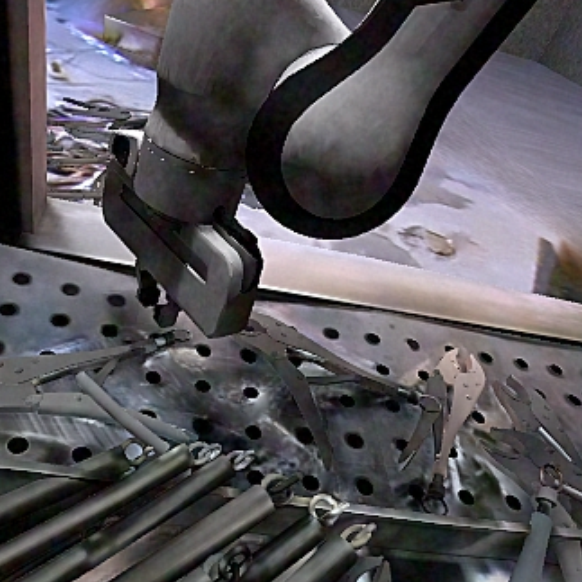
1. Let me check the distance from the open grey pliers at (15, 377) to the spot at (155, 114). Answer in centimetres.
24.9
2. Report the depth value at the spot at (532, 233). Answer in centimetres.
193.2
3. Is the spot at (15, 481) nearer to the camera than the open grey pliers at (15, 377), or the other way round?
spot at (15, 481)
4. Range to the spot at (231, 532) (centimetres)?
29.1
